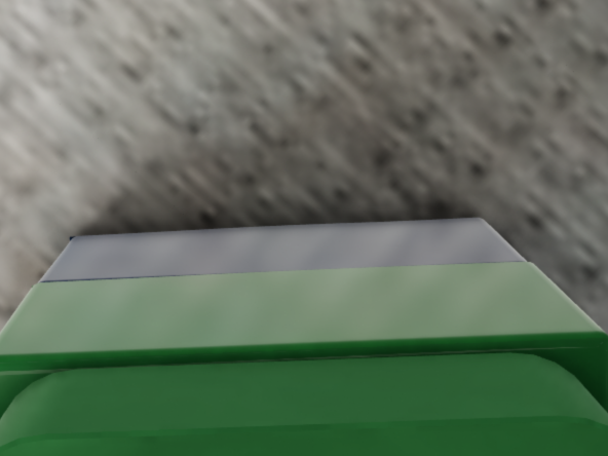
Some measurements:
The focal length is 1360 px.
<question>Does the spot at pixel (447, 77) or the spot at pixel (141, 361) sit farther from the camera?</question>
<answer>The more distant is the spot at pixel (447, 77).</answer>
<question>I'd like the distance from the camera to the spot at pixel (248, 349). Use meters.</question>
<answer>Maybe 0.134 m.</answer>
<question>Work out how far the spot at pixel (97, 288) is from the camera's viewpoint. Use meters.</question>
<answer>Roughly 0.165 m.</answer>
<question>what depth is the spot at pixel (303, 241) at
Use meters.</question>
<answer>It's 0.192 m away.</answer>
